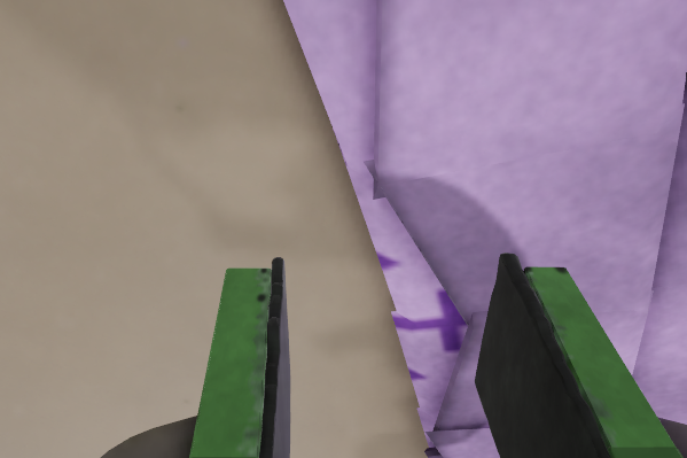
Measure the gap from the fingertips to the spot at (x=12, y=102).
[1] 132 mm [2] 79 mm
[1]
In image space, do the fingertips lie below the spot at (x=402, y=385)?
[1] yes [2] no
[2]
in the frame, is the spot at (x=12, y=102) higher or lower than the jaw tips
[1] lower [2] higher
[2]
